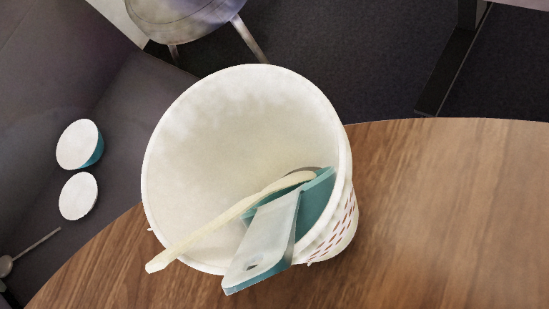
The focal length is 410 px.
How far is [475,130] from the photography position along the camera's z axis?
0.247m

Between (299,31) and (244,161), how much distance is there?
1.535 m

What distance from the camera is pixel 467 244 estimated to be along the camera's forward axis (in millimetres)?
230

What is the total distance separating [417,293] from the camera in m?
0.231

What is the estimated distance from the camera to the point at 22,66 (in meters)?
1.207

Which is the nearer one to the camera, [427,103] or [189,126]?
[189,126]

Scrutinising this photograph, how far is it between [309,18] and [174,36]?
602 mm

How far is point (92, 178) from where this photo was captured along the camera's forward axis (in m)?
1.306

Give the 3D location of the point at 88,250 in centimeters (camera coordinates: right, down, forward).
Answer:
(-15.4, 8.0, 33.7)

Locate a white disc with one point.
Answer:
(81, 188)

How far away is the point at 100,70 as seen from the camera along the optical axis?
4.622 ft

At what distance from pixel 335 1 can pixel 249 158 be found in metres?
1.574

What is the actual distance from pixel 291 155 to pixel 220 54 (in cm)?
163.5

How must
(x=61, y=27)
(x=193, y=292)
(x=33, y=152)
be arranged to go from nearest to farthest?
(x=193, y=292), (x=61, y=27), (x=33, y=152)

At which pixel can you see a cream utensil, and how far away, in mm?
[224, 218], 169 mm

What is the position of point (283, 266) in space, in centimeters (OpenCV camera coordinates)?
(0.3, 3.3, 11.9)

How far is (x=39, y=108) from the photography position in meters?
1.299

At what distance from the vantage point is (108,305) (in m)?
0.312

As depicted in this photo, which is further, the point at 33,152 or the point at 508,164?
the point at 33,152

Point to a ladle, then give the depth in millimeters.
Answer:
(6, 267), 1331 millimeters

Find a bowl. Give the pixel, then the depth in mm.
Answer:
(71, 153), 1379 mm
